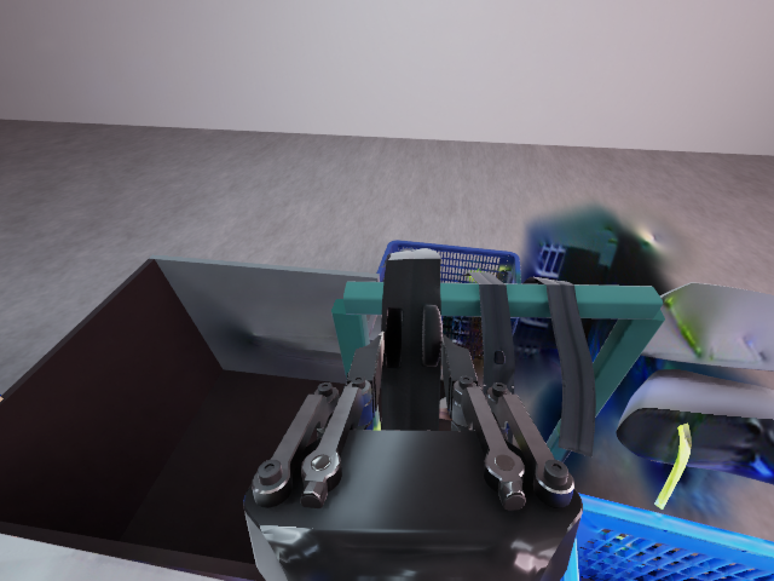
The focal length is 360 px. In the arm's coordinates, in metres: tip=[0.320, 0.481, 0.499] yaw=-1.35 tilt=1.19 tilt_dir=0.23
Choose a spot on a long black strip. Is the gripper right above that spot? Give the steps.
Long black strip: pixel (576, 366)
Going straight down, the gripper lands at: (412, 546)
Offset right in the image ≈ 0.163 m
Offset up in the image ≈ 0.074 m
Image right, in the arm's axes = (cos(yaw), sin(yaw)) = (cos(-1.35), sin(-1.35)) = (0.219, -0.976)
Image up, in the arm's axes = (-sin(yaw), cos(yaw)) = (0.976, 0.219)
Move = offset right * image right + offset up * image up = 0.163 * (0.219, -0.976) + 0.074 * (0.976, 0.219) = (0.108, -0.143) m
Goal = tip + move = (0.320, 0.481) + (0.108, -0.143) = (0.428, 0.338) m
Distance to move = sqrt(0.108^2 + (-0.143)^2) = 0.179 m
Lined up (within 0.02 m)? 0.179 >= 0.02, so no
